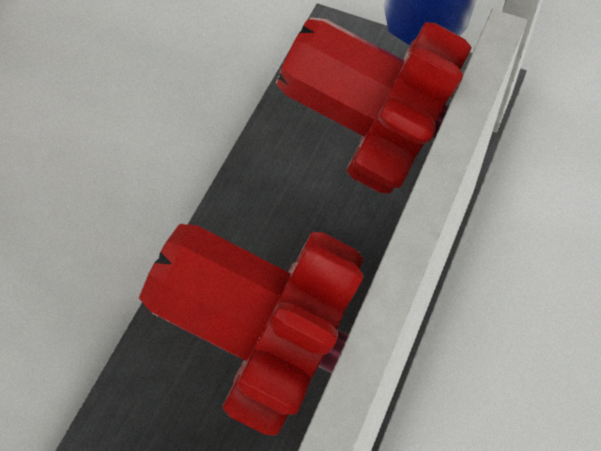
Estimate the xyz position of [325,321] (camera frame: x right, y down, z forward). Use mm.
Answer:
(5, 20, 173)

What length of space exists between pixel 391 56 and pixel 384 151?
0.026 metres

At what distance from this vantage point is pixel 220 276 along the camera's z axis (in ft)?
0.596

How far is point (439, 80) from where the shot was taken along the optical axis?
20.5 cm

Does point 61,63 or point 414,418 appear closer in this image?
point 414,418

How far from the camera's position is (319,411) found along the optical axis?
16.8 centimetres

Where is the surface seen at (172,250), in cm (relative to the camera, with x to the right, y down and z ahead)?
(-2.8, 0.5, 18.2)

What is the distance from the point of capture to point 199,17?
1.172 feet

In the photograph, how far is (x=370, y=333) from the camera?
6.95 inches

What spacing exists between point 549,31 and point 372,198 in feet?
0.402

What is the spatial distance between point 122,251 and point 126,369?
52mm

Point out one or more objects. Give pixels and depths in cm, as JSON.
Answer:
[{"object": "red rotor", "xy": [315, 63], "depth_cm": 21.4}]

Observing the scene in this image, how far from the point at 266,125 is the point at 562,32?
138 mm

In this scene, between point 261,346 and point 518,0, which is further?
point 518,0

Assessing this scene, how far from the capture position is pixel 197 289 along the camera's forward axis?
0.593 ft

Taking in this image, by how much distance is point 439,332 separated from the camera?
0.284 m

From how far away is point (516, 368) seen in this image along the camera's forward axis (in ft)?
0.909

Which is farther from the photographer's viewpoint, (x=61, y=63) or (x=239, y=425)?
(x=61, y=63)
